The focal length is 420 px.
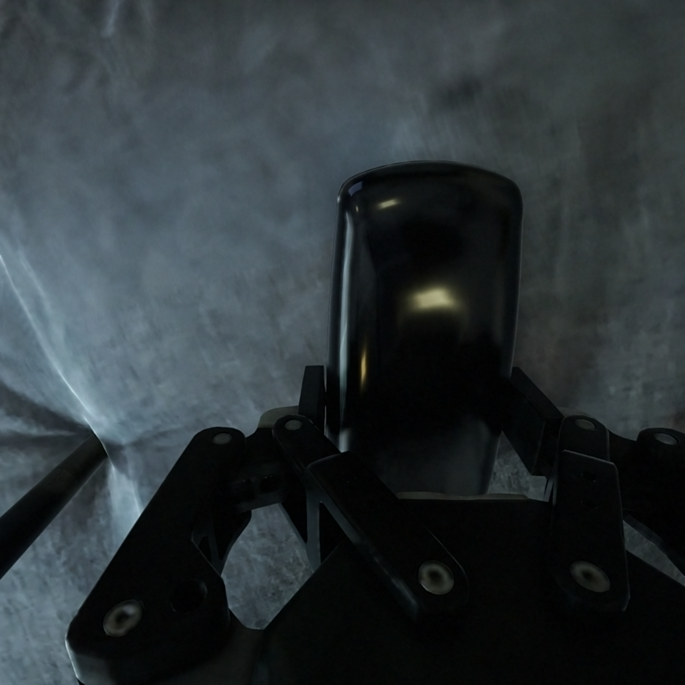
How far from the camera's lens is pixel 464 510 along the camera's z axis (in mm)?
91

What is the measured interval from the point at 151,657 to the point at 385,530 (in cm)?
4.1

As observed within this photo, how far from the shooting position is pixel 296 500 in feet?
0.40

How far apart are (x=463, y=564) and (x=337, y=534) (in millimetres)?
32

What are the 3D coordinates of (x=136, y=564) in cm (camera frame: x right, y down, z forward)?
(-3.7, 3.9, 7.5)

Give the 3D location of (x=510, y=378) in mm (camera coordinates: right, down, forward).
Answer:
(59, 13, 149)

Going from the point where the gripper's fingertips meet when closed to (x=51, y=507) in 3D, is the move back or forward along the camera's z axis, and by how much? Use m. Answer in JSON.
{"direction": "forward", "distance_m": 0.055}

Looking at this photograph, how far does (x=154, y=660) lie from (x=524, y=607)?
2.34 inches

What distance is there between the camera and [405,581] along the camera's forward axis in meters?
0.07

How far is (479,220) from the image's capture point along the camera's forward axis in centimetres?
12.1

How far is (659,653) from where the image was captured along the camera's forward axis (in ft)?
0.21

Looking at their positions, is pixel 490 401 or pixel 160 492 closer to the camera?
pixel 160 492

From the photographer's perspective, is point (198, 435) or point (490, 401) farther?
point (490, 401)

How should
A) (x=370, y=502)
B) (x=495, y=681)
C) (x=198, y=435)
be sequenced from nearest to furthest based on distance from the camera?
(x=495, y=681), (x=370, y=502), (x=198, y=435)

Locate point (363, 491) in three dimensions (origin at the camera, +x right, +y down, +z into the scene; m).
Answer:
(0.004, 0.031, 0.087)

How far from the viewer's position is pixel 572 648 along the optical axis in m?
0.07

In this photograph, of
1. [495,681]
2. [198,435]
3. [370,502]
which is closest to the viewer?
[495,681]

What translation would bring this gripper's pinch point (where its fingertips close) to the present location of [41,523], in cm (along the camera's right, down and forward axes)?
(-18.0, 7.7, 4.8)

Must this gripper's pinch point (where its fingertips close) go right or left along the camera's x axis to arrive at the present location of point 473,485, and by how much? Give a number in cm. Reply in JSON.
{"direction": "right", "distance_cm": 2.2}

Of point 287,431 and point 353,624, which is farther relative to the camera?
point 287,431

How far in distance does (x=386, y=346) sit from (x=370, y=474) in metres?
0.05

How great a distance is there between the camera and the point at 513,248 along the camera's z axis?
0.12m

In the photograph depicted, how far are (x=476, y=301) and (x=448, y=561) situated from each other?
0.253 ft

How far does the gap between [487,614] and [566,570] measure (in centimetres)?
1.5

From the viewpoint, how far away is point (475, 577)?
76 mm

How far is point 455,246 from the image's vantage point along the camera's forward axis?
0.12m

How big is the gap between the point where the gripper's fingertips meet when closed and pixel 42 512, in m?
0.20
